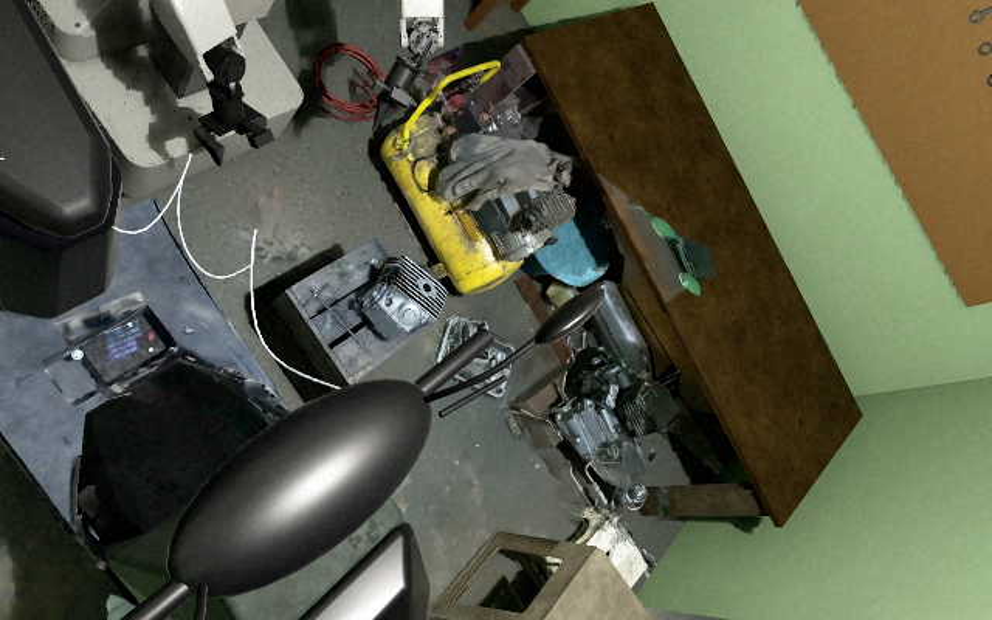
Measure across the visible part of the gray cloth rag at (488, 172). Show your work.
Real span ≈ 35.9 cm
Edges: (440, 172), (570, 172)
Span in the image = 570 - 440 = 130 px
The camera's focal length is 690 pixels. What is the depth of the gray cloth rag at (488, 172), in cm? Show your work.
Depth = focal length · real span / span in the image = 690 · 35.9 / 130 = 190.5 cm
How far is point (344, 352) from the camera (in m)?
1.647
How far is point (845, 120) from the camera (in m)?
2.190
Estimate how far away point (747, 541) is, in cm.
228.8
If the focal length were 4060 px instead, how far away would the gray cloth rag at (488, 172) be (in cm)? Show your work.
Depth = focal length · real span / span in the image = 4060 · 35.9 / 130 = 1121.2 cm
